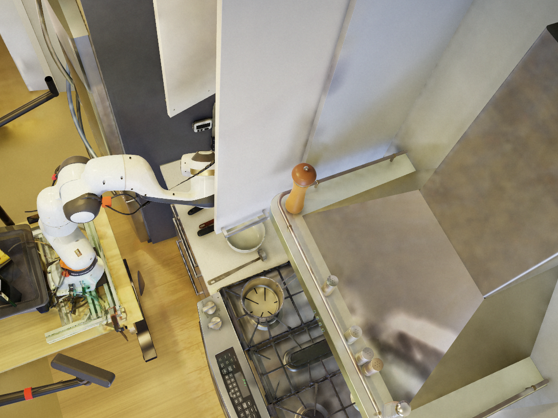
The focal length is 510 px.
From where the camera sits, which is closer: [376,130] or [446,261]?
[446,261]

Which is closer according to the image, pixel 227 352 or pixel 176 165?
pixel 227 352

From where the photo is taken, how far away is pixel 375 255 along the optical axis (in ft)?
4.217

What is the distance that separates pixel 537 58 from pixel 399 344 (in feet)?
2.455

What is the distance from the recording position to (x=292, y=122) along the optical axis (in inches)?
51.60

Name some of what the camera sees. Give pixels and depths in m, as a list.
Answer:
- silver saucepan (272, 290): 2.144 m
- pepper mill (296, 195): 1.377 m

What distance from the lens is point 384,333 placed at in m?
1.279

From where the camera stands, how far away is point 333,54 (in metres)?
1.133

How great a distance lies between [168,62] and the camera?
166.1 centimetres

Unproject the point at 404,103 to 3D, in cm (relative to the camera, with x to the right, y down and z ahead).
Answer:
(35.5, -29.8, 144.1)

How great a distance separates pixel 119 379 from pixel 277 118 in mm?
2133

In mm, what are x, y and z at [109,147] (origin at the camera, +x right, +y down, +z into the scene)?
(-715, -259, 2130)

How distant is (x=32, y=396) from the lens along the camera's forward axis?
1.402 metres

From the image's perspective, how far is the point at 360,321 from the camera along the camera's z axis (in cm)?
133.3

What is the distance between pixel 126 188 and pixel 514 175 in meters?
1.090

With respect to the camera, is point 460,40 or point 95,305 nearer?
point 460,40

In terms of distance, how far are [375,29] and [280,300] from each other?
1303mm

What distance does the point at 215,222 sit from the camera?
65.48 inches
